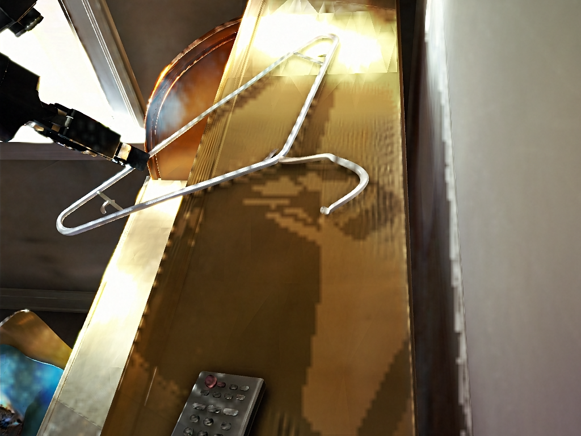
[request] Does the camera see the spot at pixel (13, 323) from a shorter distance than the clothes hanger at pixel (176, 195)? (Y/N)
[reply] N
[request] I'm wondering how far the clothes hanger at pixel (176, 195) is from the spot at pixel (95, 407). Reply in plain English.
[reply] Close to 49.9 centimetres.
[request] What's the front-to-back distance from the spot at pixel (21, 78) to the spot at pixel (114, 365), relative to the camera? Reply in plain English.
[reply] My estimate is 40.8 centimetres.
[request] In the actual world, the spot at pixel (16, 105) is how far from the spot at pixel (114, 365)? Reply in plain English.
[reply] They're about 54.9 centimetres apart.
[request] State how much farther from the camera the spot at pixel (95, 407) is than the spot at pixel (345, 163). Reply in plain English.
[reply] Around 31.3 centimetres, I think.
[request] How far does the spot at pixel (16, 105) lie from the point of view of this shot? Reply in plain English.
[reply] Close to 45.6 centimetres.
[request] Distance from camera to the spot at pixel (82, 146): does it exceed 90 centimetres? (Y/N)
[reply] N
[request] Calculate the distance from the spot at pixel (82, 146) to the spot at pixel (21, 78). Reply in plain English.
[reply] ~8.1 centimetres
